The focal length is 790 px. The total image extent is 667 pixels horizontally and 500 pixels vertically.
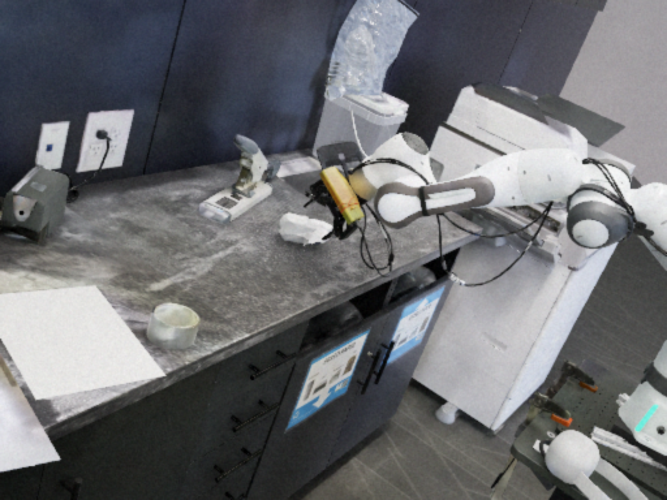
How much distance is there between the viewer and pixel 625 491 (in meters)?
1.546

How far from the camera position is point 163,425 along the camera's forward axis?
4.787 ft

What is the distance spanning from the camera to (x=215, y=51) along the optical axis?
202.9 cm

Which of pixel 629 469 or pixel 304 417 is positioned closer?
pixel 629 469

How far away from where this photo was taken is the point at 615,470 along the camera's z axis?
155.4 centimetres

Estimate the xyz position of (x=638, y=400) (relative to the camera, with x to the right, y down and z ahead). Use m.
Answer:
(0.657, 0.324, 1.698)

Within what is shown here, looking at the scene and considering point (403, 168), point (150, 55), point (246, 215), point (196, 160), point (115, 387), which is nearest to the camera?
point (115, 387)

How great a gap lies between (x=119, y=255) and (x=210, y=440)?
43.4cm

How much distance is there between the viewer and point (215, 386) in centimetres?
155.8

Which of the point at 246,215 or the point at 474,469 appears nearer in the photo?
the point at 246,215

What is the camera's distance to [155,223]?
1827mm

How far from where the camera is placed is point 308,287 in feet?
5.876

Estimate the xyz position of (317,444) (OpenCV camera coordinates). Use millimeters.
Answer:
(-47, 558, 2262)

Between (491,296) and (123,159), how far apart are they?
1.514 meters

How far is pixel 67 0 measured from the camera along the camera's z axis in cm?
158.6

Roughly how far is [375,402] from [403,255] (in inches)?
25.31

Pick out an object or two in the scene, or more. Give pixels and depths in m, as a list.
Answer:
- heavy duty stapler [246, 193]: 2.092 m
- white paper sheet [87, 358]: 1.316 m
- drawer [201, 478]: 1.726 m
- white tissue [313, 232]: 1.967 m
- clear plastic bag [364, 34]: 2.402 m
- tape roll [166, 332]: 1.397 m

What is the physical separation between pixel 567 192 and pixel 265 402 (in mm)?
812
